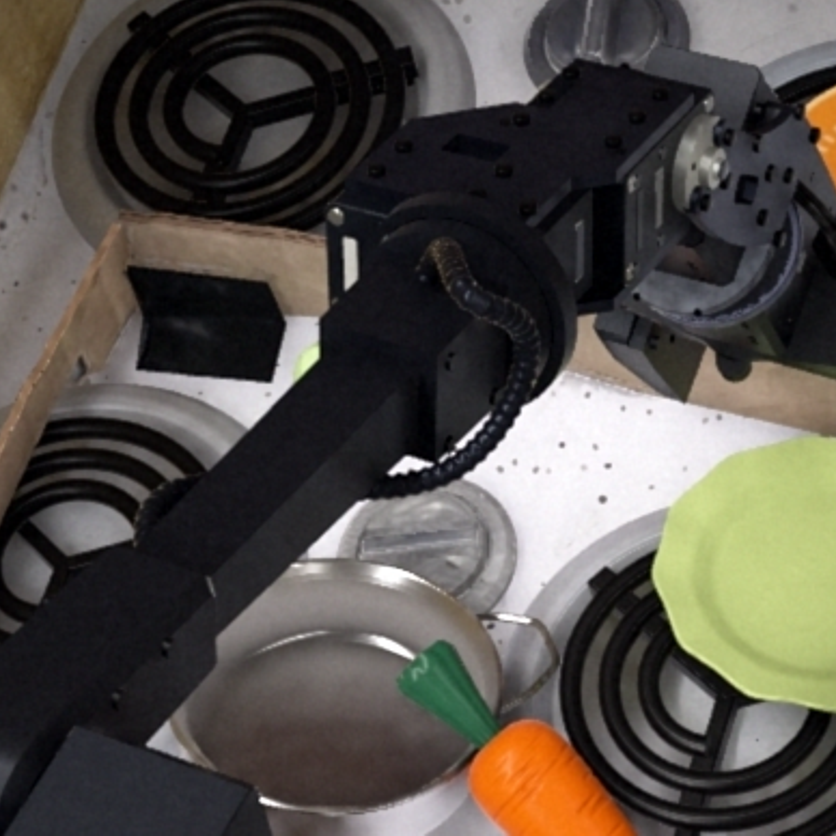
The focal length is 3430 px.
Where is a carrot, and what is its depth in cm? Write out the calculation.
Pixel: (535, 787)
Opposite edges: (469, 791), (550, 726)
Apparent size = sqrt((550 - 469)^2 + (791 - 726)^2) = 104 px
True size ≈ 2.8 cm
Depth = focal length * true size / apparent size = 3430 * 2.8 / 104 = 92.3 cm
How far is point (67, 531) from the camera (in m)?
1.03
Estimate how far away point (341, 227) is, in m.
0.72
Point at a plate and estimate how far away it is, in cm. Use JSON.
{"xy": [830, 550], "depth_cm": 96.8}
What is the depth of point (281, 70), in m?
1.11
